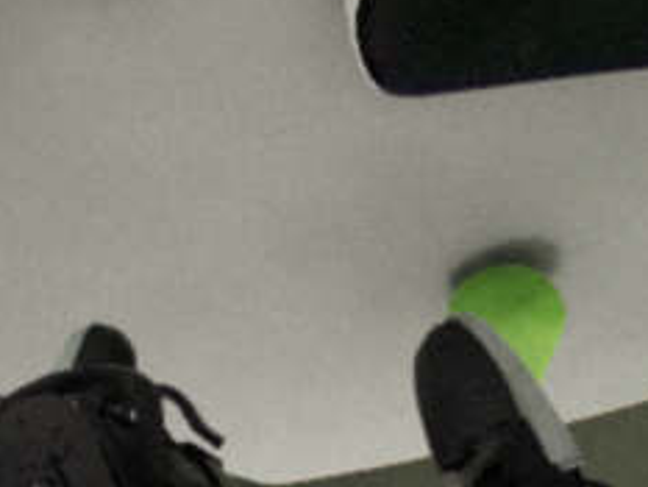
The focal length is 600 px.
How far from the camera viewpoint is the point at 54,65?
0.195 meters

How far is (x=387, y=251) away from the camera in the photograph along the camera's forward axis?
0.325 m

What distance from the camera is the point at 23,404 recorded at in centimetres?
5.8

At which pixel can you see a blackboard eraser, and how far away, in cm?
[504,1], 16.0 cm

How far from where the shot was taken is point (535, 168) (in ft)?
0.899

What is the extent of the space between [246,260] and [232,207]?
0.047 m

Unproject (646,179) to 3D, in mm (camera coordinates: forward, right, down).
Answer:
(287, 173, -37)

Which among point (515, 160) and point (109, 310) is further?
point (109, 310)

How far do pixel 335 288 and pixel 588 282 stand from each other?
6.98 inches

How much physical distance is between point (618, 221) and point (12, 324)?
1.260ft

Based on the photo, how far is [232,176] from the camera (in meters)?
0.260

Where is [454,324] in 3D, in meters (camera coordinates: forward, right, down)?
(0.142, 0.032, 0.019)

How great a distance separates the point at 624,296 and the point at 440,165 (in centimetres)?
23.3

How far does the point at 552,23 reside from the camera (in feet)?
0.551

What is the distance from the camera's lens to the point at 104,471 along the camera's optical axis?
0.053 m

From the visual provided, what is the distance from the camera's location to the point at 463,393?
0.126m
